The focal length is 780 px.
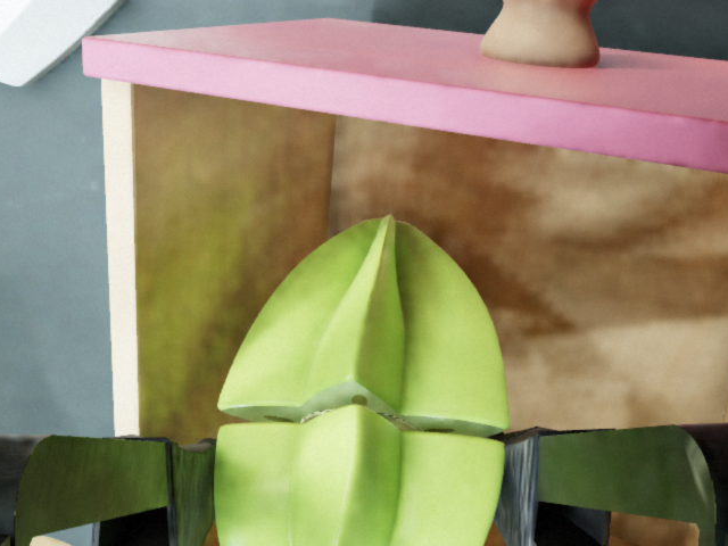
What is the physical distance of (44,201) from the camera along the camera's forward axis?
25.5cm

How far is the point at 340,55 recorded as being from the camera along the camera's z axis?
115 mm

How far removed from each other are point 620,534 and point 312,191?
116 millimetres

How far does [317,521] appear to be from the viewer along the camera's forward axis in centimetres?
11.7

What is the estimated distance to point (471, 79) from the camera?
0.333 feet

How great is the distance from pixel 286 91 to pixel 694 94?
0.05 meters

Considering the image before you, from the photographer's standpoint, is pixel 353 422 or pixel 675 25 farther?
pixel 675 25

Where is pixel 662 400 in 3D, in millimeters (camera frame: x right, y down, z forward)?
(69, 30, 185)

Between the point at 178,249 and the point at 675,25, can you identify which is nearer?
the point at 178,249

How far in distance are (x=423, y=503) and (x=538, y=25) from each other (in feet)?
0.25

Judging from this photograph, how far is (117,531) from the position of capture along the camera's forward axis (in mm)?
121

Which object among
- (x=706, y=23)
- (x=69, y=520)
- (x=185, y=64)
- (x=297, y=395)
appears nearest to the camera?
(x=69, y=520)

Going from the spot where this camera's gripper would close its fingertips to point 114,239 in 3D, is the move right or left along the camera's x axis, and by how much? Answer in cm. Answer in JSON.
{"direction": "left", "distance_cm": 3.7}

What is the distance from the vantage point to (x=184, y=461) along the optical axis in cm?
12.1

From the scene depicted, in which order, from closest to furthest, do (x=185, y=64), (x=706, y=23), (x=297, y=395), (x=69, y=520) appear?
(x=69, y=520)
(x=185, y=64)
(x=297, y=395)
(x=706, y=23)

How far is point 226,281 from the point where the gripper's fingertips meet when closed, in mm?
42

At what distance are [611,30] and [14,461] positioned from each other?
0.509 feet

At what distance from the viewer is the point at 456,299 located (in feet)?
0.48

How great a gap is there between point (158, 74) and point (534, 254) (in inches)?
4.13

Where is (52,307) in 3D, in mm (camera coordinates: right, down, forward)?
(-108, 12, 269)

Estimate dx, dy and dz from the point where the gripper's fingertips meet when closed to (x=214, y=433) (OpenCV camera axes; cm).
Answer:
(-2.9, -0.1, 1.5)

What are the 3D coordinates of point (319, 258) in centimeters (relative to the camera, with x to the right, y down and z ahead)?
(-0.9, -0.3, 15.6)

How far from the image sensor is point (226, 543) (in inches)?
5.08

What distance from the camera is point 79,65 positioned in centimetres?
23.3

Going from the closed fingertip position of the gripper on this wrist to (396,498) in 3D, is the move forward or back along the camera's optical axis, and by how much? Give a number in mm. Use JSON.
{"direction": "back", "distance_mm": 26}

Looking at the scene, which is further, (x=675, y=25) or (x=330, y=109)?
(x=675, y=25)
